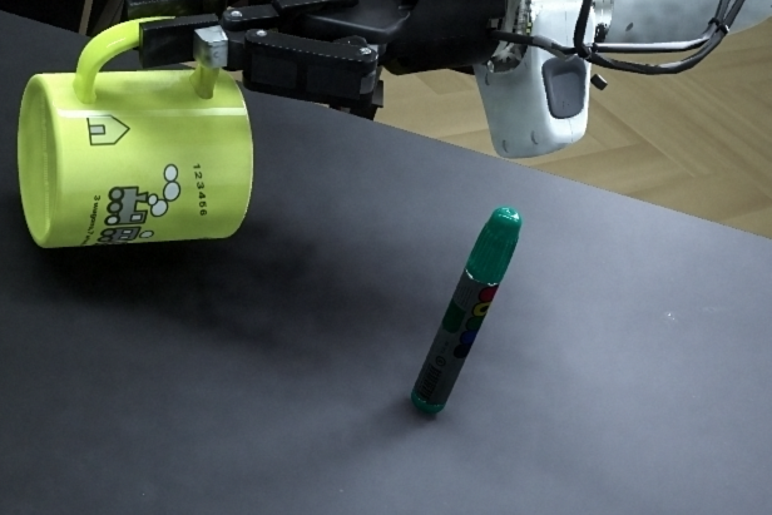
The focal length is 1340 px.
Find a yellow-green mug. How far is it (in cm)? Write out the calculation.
Position in the image: (104, 158)
Endpoints: (127, 21), (140, 241)
Apparent span = sqrt((140 - 127)**2 + (241 - 21)**2) = 220 px
Real span ~ 10.8 cm
Depth = focal length * real span / apparent span = 1340 * 10.8 / 220 = 65.8 cm
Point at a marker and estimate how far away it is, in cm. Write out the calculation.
Position in the image: (439, 382)
Endpoints: (436, 335), (469, 350)
Apparent span = sqrt((469 - 436)**2 + (350 - 335)**2) = 36 px
Real span ~ 1.7 cm
Depth = focal length * real span / apparent span = 1340 * 1.7 / 36 = 63.3 cm
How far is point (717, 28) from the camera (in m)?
0.635
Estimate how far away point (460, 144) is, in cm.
239.8
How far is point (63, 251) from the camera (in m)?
0.671
